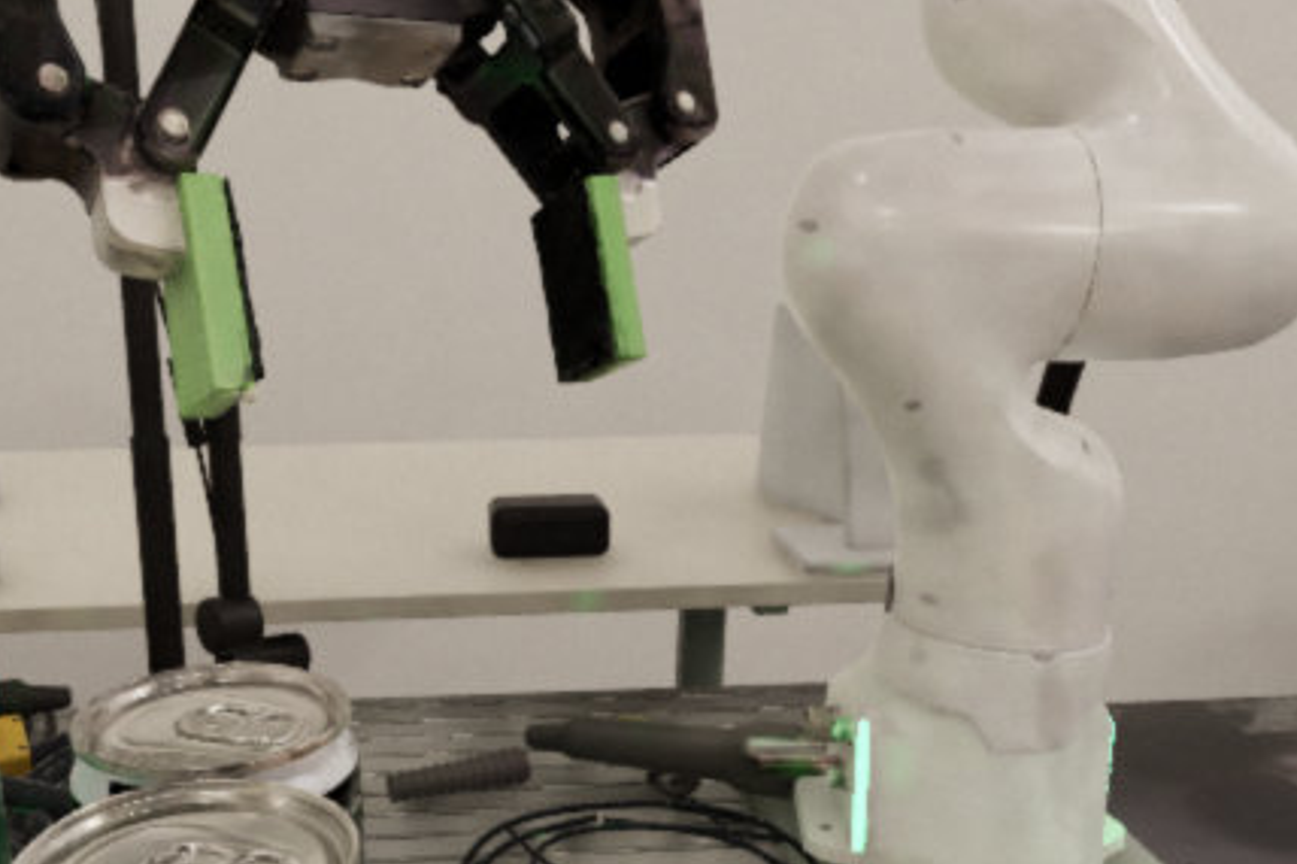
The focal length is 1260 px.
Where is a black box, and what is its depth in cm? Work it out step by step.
Position in the image: (580, 516)
Opposite edges: (488, 527), (609, 527)
Apparent span = 609 - 488 = 121 px
Physical span: about 9.9 cm
Distance from the camera = focal length * physical span / apparent span = 1260 * 9.9 / 121 = 103.1 cm
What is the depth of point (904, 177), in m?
0.57
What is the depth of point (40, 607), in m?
0.94
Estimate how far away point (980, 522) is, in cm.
61.7
